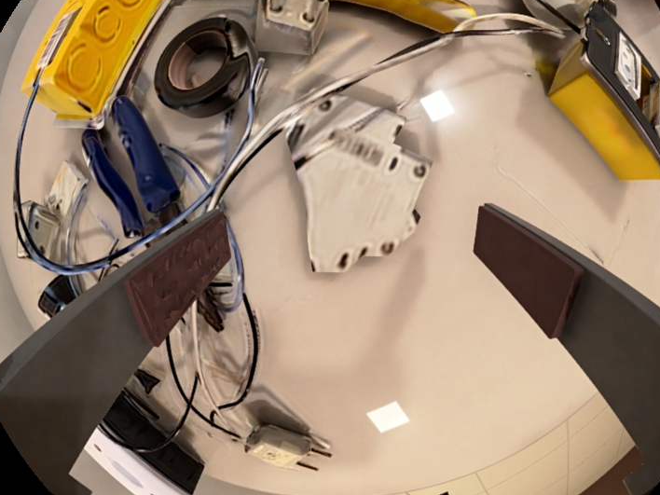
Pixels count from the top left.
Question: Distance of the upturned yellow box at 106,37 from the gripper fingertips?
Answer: 200 millimeters

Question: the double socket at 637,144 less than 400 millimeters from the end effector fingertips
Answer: Yes

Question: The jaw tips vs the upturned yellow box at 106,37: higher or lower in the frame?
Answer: Lower

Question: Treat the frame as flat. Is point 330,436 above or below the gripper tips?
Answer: Below

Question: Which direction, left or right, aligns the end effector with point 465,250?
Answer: Right

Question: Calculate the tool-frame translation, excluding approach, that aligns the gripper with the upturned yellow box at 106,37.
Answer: Left 157 millimeters / up 117 millimeters

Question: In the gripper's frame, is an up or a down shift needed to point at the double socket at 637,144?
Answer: Up

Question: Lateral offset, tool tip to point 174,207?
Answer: Left 97 millimeters

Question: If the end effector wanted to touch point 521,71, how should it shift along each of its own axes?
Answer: Right 111 millimeters / up 86 millimeters / forward 70 millimeters

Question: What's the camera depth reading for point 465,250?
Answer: 144 millimeters

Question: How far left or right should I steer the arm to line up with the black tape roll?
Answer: Left 65 millimeters

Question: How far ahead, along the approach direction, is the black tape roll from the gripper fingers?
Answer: 49 millimeters

